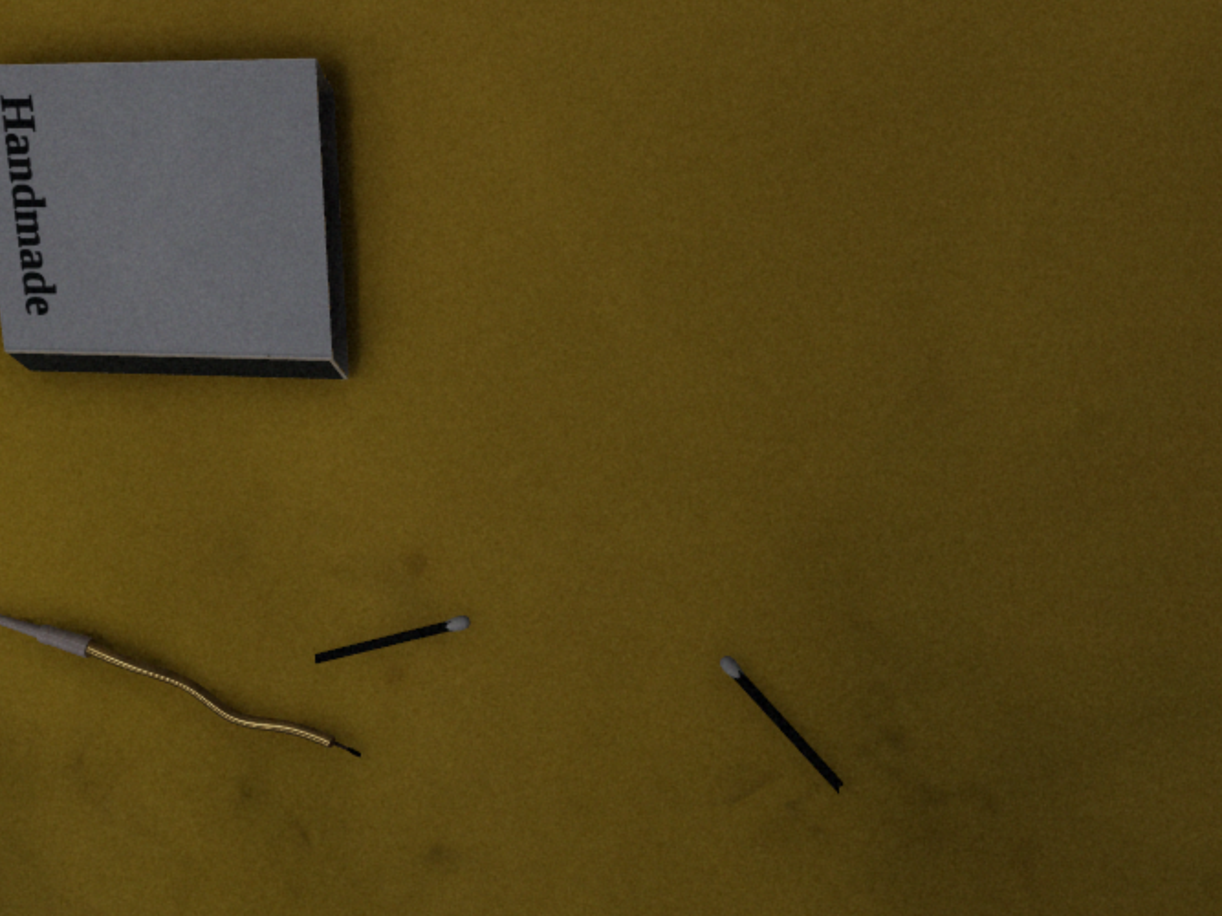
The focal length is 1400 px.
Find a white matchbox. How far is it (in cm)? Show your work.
Position in the image: (134, 171)
Opposite edges: (155, 62), (161, 373)
Apparent span = √((161 − 155)² + (373 − 62)²) = 311 px
Physical span ≈ 7.0 cm
Distance from the camera = focal length × physical span / apparent span = 1400 × 7.0 / 311 = 31.5 cm
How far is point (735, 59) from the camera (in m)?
0.298
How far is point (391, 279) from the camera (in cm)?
32.9
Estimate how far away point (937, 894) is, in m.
0.349
